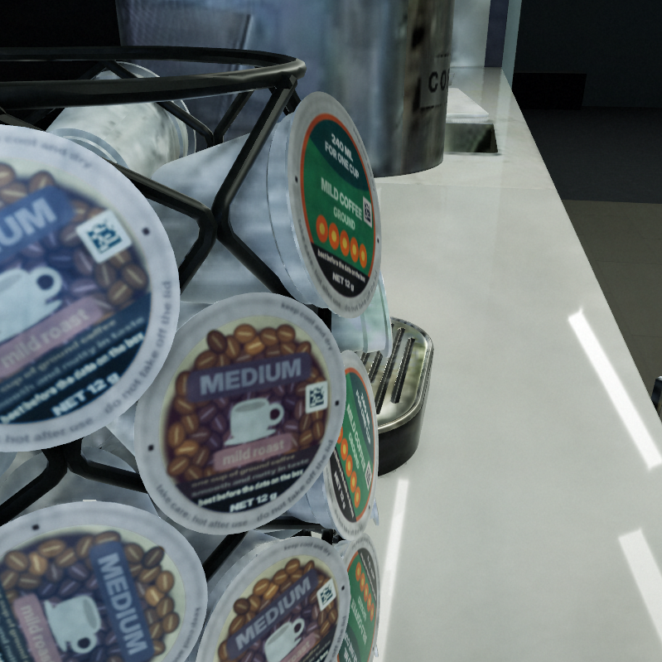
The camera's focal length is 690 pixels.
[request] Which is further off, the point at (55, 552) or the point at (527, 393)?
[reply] point at (527, 393)
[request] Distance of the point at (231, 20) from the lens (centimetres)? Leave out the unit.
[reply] 34.7
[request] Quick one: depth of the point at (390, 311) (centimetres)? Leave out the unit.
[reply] 72.5
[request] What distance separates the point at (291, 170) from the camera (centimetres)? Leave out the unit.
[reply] 13.5
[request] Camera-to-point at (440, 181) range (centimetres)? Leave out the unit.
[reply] 128.5
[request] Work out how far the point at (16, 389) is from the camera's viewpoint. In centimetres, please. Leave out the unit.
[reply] 10.7
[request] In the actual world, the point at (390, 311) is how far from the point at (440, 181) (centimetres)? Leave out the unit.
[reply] 63.1
